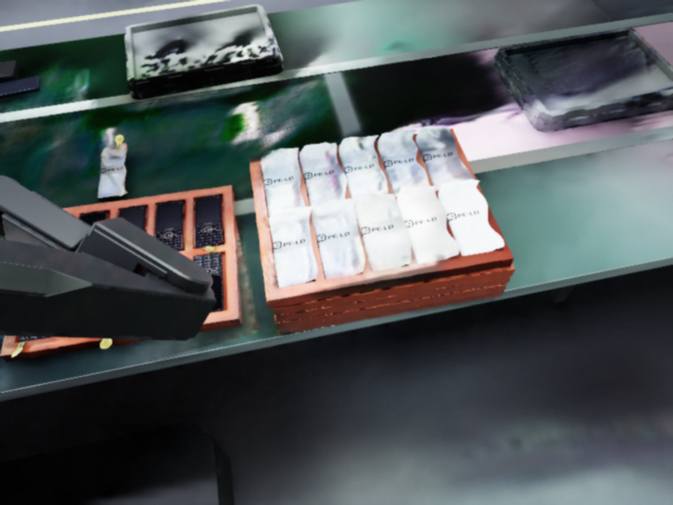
Question: Is the white pouch at (x=295, y=251) in excess of 2 m from the lens? Write 1 for yes and 0 for no.
Answer: 0

Question: Is the point at (x=67, y=113) in excess of 0.58 m from the lens? Write 1 for yes and 0 for no.
Answer: 1

Question: Is the divided tray at (x=228, y=320) in excess of 1.3 m from the lens? Write 1 for yes and 0 for no.
Answer: 0

Question: Is the point at (x=436, y=386) in excess of 3 m from the lens? Write 1 for yes and 0 for no.
Answer: 0

Question: Is the point at (x=382, y=430) in excess of 1 m from the lens? Write 1 for yes and 0 for no.
Answer: 1

